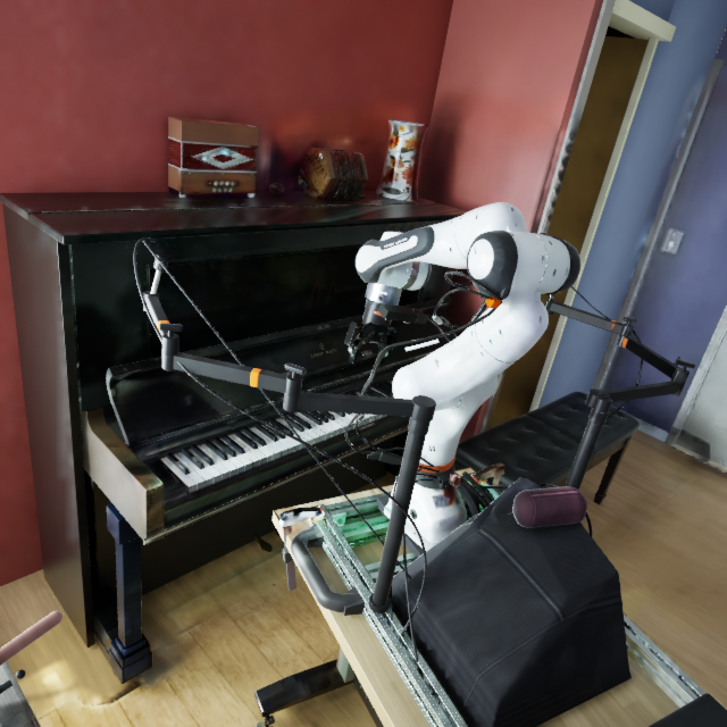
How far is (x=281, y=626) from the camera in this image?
78.47 inches

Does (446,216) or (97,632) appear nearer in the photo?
(97,632)

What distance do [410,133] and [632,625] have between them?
1.750 meters

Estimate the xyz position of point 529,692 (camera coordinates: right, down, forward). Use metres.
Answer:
(0.274, 0.541, 0.963)

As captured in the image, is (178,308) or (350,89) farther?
(350,89)

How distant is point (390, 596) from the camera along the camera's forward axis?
1133 mm

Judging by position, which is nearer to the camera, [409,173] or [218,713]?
[218,713]

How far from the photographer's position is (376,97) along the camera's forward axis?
2.236 metres

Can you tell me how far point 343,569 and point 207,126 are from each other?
1.281 m

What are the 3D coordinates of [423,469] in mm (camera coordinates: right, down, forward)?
(132, 235, 1296)

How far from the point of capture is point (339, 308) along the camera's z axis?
2.002 metres

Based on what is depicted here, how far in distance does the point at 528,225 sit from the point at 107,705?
2135 millimetres

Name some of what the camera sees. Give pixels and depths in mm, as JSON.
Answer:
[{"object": "piano", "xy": [132, 509], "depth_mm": 1381}, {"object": "white floral vase", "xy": [393, 186], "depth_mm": 2265}, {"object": "brown concertina", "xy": [327, 172], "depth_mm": 1977}, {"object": "maroon pouch", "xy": [527, 507], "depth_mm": 1149}, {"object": "button accordion", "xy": [211, 167], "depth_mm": 1758}]

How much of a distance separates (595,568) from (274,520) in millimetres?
712

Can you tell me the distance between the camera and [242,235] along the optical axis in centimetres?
159.1

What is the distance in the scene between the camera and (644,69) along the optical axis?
2.474m

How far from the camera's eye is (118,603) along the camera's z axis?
5.257 feet

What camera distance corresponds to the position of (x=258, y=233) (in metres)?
1.626
